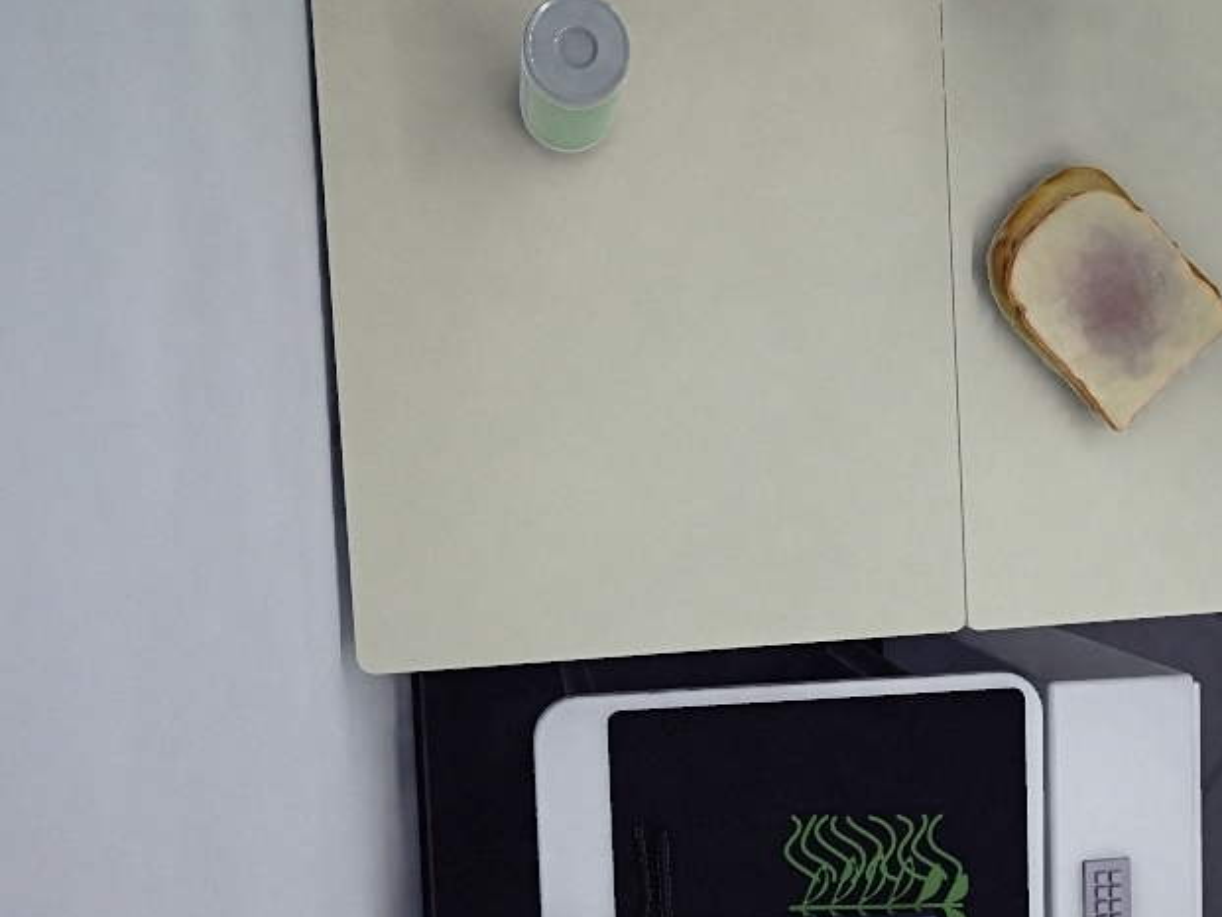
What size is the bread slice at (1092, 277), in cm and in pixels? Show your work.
Actual size ≈ 13.7 cm
Endpoints: (1041, 218), (1175, 373)
Size in pixels = sqrt((1175 - 1041)^2 + (373 - 218)^2) = 205 px
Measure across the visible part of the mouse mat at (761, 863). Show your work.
Actual size ≈ 33.5 cm
Endpoints: (614, 870), (1028, 853)
Size in pixels = sqrt((1028 - 614)^2 + (870 - 853)^2) = 414 px
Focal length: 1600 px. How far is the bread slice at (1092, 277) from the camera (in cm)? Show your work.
Depth = focal length * actual size / size in pixels = 1600 * 13.7 / 205 = 106.9 cm
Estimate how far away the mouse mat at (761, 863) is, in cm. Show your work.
Depth = focal length * actual size / size in pixels = 1600 * 33.5 / 414 = 129.5 cm
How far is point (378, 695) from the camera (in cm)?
132.0
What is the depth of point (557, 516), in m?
1.048
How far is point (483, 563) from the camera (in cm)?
104.3
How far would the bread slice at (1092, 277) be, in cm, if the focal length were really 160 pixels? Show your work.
Depth = focal length * actual size / size in pixels = 160 * 13.7 / 205 = 10.7 cm
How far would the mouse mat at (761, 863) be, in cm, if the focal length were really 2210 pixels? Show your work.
Depth = focal length * actual size / size in pixels = 2210 * 33.5 / 414 = 178.8 cm
